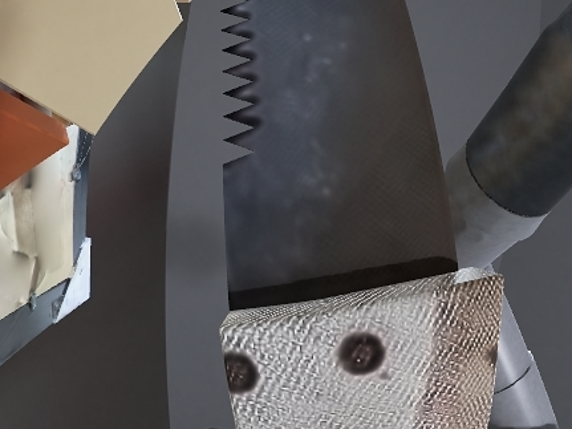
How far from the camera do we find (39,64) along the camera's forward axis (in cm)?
8.8

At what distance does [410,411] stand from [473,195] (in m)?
0.217

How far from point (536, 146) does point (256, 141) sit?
0.614 feet

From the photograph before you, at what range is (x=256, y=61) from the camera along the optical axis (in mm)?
110

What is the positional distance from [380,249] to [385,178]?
19mm

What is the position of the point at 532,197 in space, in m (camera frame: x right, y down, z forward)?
(0.163, -0.010, 0.235)

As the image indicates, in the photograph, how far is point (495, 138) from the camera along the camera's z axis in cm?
23.7

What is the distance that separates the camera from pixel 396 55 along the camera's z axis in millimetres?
109

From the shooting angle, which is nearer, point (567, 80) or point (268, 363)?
point (268, 363)

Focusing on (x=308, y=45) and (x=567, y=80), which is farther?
(x=567, y=80)

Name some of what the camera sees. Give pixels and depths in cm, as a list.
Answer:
- pruning saw (324, 428): 9.1 cm

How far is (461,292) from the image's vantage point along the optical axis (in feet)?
0.297

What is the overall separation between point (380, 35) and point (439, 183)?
1.85 inches

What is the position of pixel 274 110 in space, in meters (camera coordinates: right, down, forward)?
(-0.003, -0.028, 0.109)

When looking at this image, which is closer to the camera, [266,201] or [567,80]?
[266,201]

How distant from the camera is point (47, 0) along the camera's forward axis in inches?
2.97

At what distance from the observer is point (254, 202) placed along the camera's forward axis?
10.9 centimetres

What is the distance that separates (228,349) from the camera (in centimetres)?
9.1
